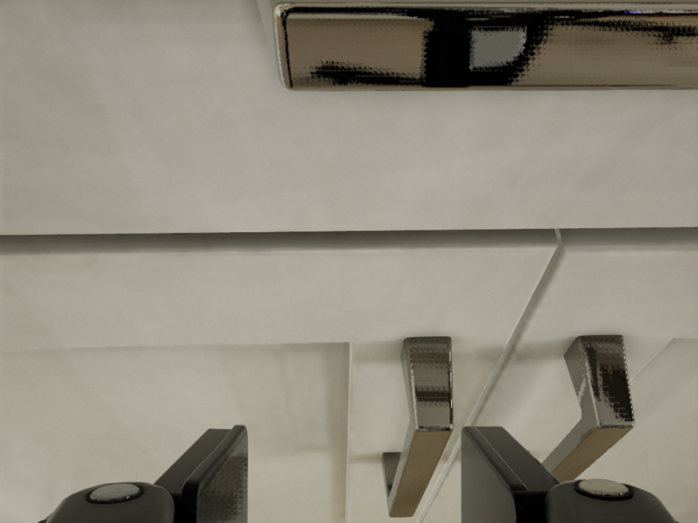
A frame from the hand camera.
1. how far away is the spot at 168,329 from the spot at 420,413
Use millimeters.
I get 87 millimeters.
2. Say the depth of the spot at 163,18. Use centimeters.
The camera is 10.3 centimeters from the spot at 163,18.
